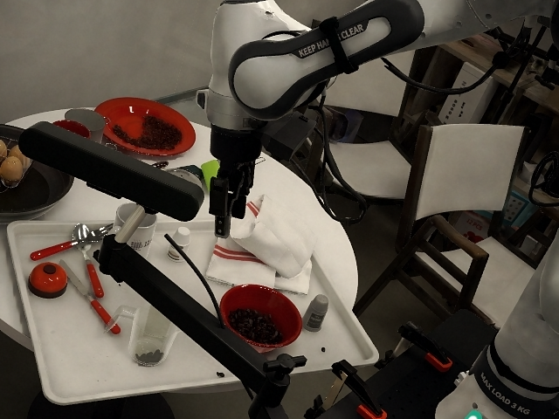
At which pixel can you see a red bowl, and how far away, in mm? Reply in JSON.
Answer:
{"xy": [286, 312], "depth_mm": 1559}

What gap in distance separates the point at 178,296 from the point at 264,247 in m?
0.908

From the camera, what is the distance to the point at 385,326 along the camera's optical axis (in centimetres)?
285.0

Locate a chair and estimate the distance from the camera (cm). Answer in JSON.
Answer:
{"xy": [479, 151], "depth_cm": 264.4}

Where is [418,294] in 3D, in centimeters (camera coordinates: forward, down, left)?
(247.9, 26.5, -43.3)

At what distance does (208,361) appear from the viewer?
144.8cm

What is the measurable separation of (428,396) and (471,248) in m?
1.029

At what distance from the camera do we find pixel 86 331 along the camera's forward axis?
141.7 cm

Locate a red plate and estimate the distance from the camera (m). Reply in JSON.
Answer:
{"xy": [127, 106], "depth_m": 2.052}

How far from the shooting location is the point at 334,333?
5.300 ft

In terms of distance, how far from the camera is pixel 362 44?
92.3cm

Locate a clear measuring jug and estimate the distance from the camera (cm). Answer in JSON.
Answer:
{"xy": [150, 326], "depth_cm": 142.9}

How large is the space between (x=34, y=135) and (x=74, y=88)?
1531mm

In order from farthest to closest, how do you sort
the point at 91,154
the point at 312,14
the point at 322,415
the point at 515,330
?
the point at 312,14
the point at 322,415
the point at 515,330
the point at 91,154

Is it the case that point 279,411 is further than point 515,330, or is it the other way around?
point 515,330

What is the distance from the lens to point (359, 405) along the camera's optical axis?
1241 millimetres

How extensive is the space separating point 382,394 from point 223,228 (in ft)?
1.242

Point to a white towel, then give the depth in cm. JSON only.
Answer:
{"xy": [262, 215], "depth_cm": 175.9}

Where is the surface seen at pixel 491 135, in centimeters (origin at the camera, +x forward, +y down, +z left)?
(263.7, -24.4, -70.1)

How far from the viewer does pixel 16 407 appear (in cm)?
211.3

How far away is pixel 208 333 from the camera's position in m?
0.734

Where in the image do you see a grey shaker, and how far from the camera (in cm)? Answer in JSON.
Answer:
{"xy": [314, 323], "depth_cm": 158.8}
